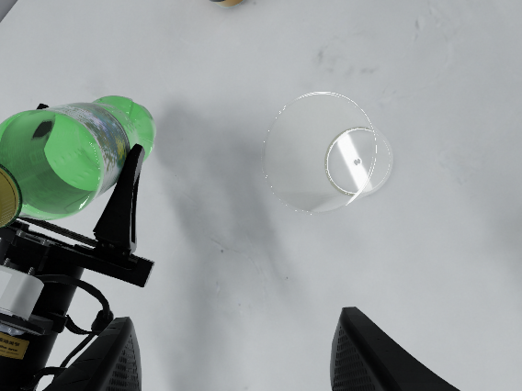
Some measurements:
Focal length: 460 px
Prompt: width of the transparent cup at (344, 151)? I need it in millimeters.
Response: Roughly 76 millimetres.

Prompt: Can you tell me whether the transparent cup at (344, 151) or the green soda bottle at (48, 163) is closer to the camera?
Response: The green soda bottle.

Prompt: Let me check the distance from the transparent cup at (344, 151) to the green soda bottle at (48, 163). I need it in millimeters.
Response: Roughly 229 millimetres.

